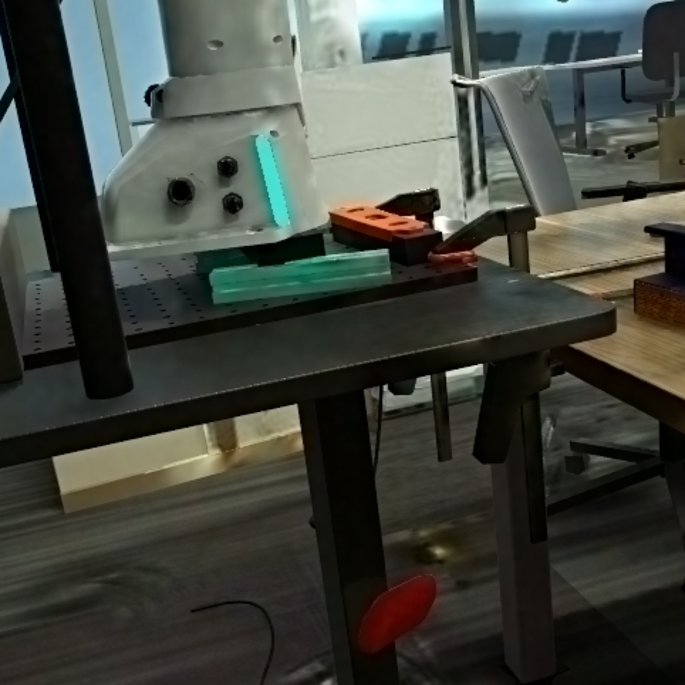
Work out how far the spot at pixel 309,172 is from the spot at pixel 412,265. In millimeters, please.
approximately 123mm
What's the depth to the spot at pixel 103,371? In millimeters, please.
approximately 613mm
What is the depth value of the spot at pixel 263,373? In millimeters, please.
approximately 631mm
Does the camera see the spot at pixel 309,172 at a greater distance than the spot at pixel 587,233? True or false?
false
